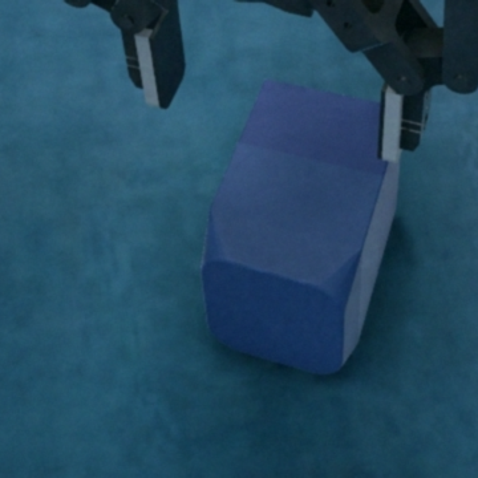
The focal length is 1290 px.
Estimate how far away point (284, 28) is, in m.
0.641
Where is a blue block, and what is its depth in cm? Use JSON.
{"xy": [279, 247], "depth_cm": 48.0}
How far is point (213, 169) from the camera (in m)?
0.586
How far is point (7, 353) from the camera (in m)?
0.526
